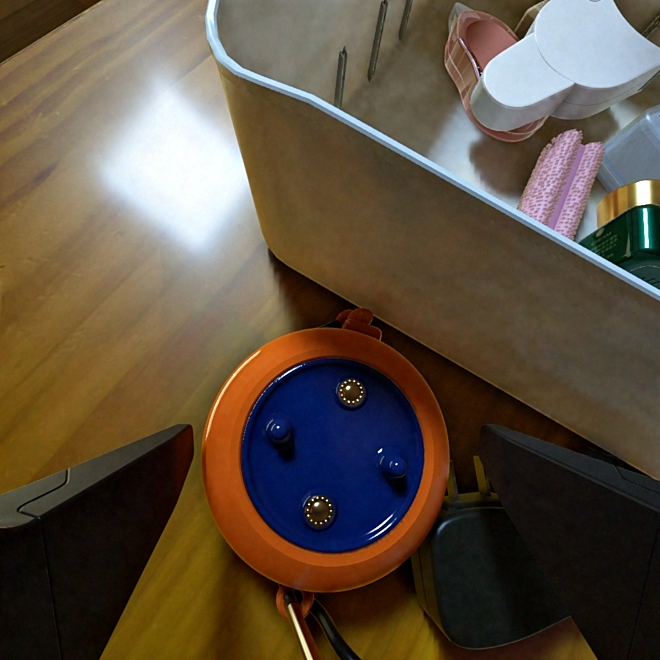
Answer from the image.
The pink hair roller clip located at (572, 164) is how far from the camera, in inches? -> 6.4
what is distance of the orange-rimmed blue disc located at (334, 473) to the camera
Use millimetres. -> 105
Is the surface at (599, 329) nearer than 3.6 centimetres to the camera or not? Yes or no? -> No
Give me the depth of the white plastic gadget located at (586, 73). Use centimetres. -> 16.0
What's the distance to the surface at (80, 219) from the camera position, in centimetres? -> 15.0
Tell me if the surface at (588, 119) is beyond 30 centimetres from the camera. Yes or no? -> No
